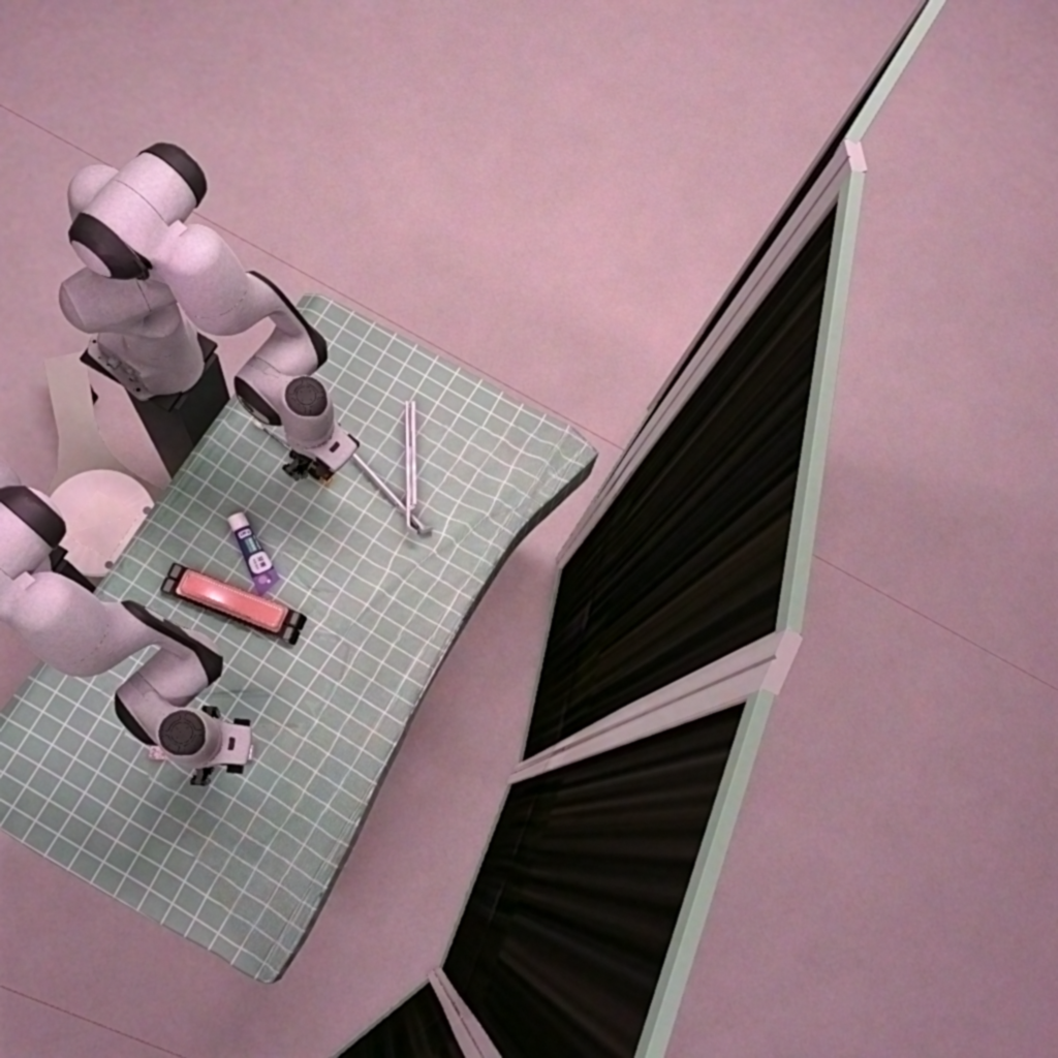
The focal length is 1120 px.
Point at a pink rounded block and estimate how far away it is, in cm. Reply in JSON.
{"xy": [220, 593], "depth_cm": 209.5}
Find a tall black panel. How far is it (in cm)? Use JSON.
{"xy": [602, 790], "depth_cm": 161.9}
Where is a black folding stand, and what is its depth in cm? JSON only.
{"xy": [287, 630], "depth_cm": 211.3}
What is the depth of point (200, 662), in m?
1.77
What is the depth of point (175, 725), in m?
1.71
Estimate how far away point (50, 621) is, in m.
1.47
